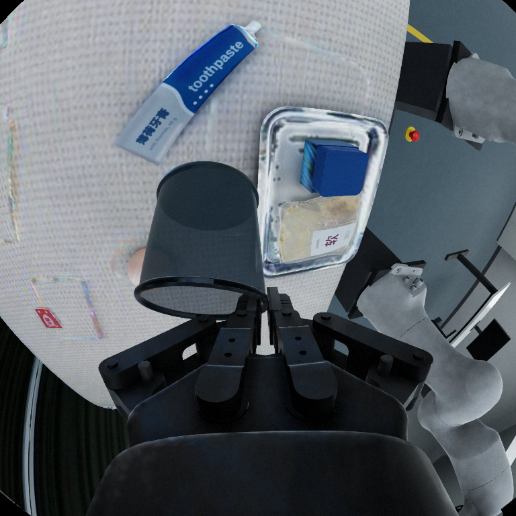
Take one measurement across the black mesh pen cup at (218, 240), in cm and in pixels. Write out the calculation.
Physical span ≈ 7.1 cm
Edges: (147, 240), (260, 240)
Span in pixels = 260 - 147 = 113 px
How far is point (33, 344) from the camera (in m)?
0.334
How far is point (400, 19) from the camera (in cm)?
17.6
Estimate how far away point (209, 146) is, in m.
0.247
